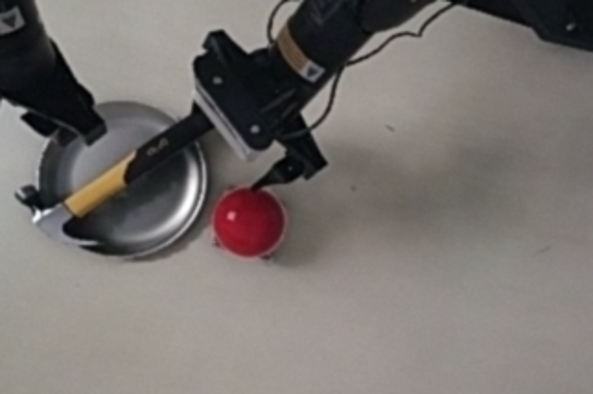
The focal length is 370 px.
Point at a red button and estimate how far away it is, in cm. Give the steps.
Location: (249, 236)
Edges: (212, 218), (285, 225)
Span in pixels = sqrt((285 - 212)^2 + (225 - 218)^2) = 73 px
True span: about 8.8 cm
Distance = focal length * true span / span in pixels = 370 * 8.8 / 73 = 44.6 cm
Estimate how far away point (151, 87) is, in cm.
50.3
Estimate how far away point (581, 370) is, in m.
0.566
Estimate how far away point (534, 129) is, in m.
0.591
